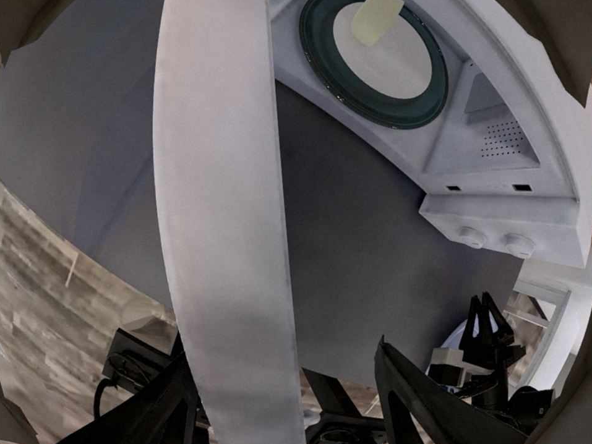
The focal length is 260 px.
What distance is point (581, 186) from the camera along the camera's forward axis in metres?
0.137

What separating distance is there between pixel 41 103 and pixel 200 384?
1.474 ft

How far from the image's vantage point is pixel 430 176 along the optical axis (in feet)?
1.029

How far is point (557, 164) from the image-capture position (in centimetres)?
13.8

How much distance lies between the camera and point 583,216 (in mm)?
141

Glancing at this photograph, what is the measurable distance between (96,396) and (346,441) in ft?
1.394

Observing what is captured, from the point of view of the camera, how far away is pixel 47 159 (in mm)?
243

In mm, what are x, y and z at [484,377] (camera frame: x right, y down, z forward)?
(246, 201, 234)

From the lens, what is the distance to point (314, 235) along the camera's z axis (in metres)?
0.351

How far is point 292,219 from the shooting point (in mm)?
341

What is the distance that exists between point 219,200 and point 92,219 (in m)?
0.324

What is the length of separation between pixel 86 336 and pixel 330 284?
52.39 inches

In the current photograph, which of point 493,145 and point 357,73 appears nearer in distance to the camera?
point 493,145

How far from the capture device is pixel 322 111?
339 millimetres

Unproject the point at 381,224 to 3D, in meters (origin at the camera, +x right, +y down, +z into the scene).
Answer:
(0.128, 0.004, 0.376)

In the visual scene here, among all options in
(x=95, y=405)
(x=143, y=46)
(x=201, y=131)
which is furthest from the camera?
(x=143, y=46)

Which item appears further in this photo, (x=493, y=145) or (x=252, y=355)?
(x=493, y=145)
